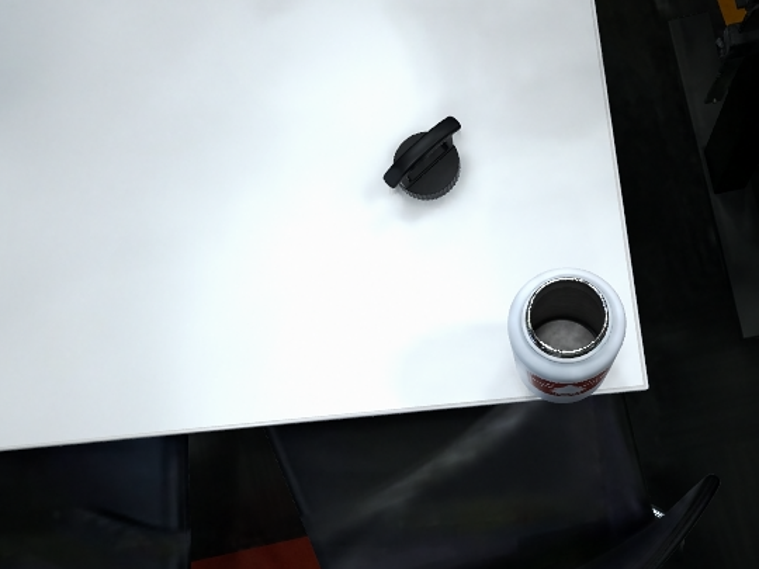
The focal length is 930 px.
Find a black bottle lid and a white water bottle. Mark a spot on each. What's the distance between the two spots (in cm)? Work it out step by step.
Black bottle lid: at (433, 149), depth ≈ 92.2 cm
White water bottle: at (585, 329), depth ≈ 90.8 cm
Difference across the image ≈ 23.0 cm
Depth difference = 92.2 − 90.8 = 1.4 cm
Straight-line distance = √(difference across the image² + depth difference²) = √(23.0² + 1.4²) = 23.0 cm
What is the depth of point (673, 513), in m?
0.864
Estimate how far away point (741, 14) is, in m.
1.644
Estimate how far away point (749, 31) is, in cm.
88.2
